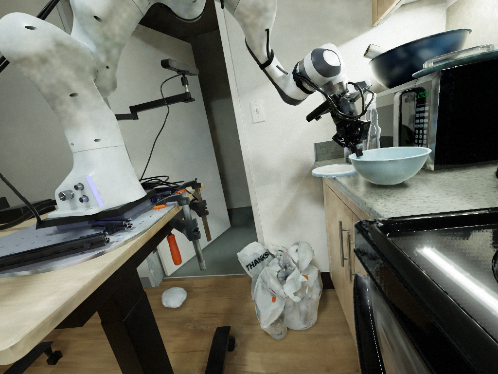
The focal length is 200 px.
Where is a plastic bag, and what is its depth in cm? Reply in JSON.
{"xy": [295, 299], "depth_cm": 90.2}
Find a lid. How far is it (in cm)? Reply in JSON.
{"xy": [325, 171], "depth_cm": 78.5}
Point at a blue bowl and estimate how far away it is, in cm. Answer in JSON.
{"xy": [368, 166], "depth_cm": 50.9}
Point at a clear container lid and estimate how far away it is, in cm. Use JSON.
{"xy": [471, 50], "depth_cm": 47.9}
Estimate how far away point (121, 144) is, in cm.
50.1
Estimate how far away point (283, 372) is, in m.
0.909
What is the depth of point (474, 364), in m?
0.109
